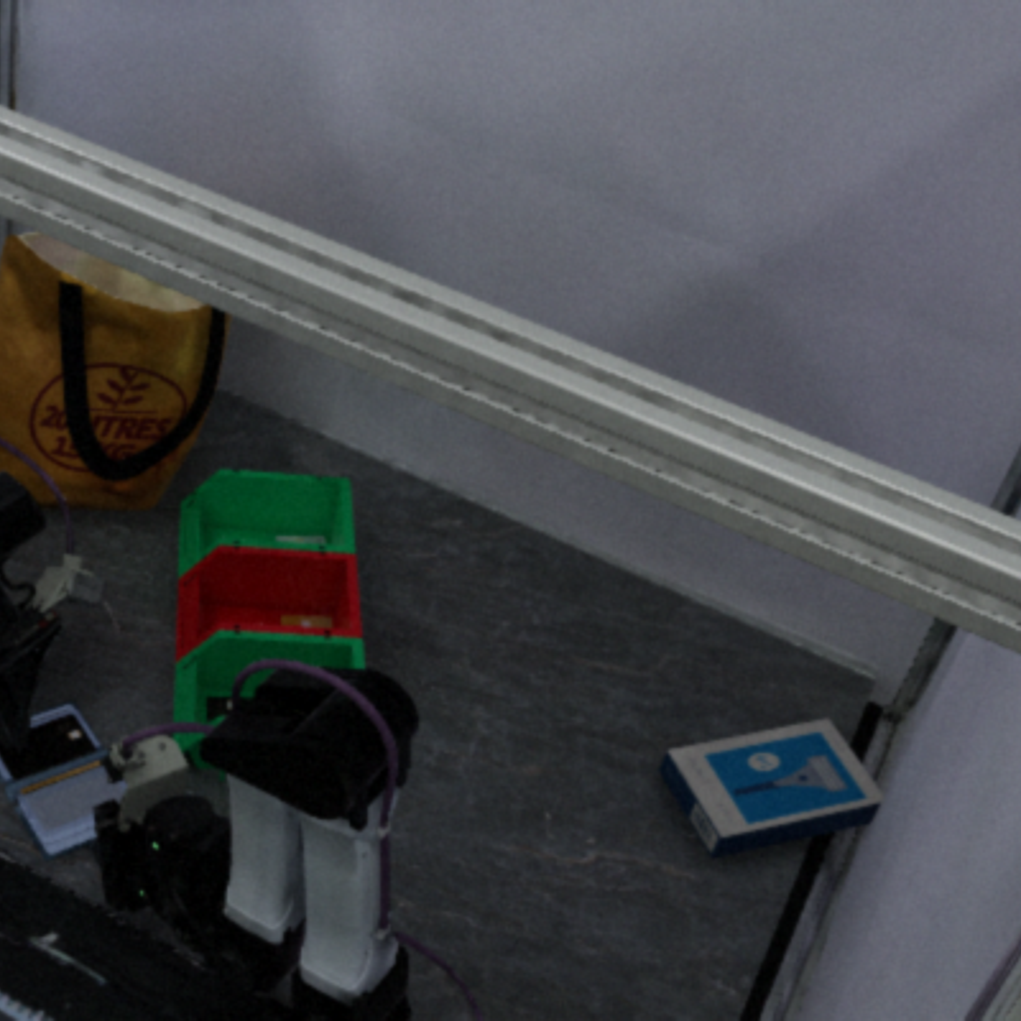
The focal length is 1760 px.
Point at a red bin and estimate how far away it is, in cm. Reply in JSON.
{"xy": [213, 601], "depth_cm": 183.2}
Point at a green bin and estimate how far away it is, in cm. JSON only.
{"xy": [213, 516], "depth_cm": 191.7}
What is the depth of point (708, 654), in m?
1.878
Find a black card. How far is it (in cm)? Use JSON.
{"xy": [67, 741], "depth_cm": 166.4}
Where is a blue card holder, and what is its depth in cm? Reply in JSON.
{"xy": [44, 815], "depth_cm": 159.2}
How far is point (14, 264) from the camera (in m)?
1.799
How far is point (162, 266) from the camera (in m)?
0.670
